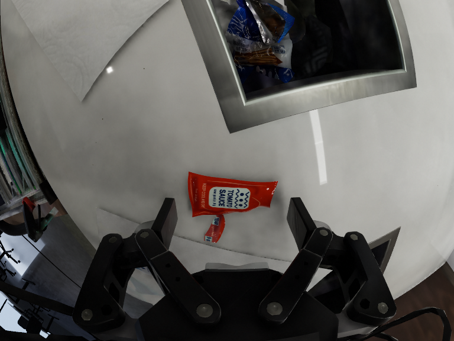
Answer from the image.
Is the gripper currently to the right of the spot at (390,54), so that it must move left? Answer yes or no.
No
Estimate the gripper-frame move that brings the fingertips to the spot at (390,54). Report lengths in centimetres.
14.7 cm right; 13.6 cm up; 1.8 cm forward
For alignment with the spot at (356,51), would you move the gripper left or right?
Right
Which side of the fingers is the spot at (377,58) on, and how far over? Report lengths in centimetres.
14.9 cm right
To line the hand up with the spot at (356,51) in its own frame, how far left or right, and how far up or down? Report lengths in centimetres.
14.6 cm right; 14.2 cm up
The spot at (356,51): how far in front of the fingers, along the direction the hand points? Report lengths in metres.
0.077 m
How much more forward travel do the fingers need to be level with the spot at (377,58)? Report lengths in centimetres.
4.0 cm
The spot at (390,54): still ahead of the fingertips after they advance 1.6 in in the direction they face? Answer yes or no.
No
